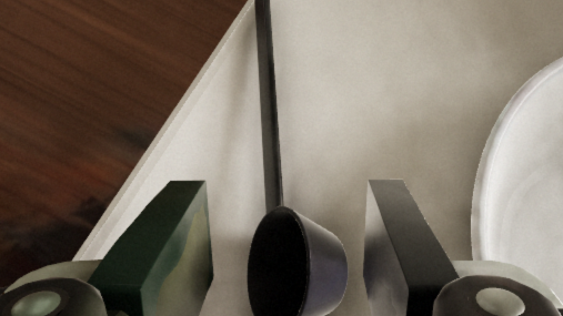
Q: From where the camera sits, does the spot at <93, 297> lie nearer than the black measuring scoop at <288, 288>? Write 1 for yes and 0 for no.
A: 1
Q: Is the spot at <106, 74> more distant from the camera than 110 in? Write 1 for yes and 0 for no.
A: 0
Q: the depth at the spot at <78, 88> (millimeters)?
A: roughly 1110 mm
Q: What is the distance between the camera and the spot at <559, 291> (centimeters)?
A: roughly 14.9 cm
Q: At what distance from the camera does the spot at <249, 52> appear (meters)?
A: roughly 0.167 m
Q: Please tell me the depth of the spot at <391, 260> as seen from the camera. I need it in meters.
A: roughly 0.062 m
